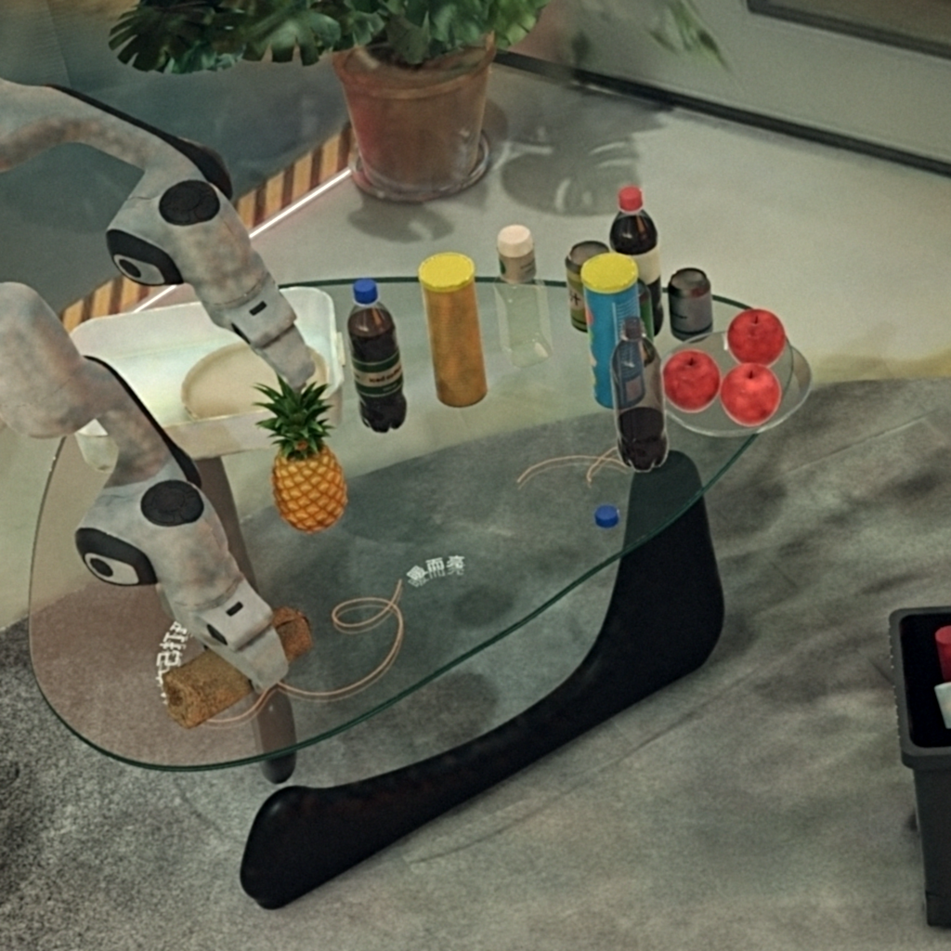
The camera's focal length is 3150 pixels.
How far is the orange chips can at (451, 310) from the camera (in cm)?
426.8
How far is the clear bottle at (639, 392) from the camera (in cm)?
396.9
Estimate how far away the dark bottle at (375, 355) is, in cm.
403.2
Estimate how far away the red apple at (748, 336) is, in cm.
407.3
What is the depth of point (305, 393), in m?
3.856
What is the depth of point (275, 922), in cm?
396.1
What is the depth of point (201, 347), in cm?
423.5
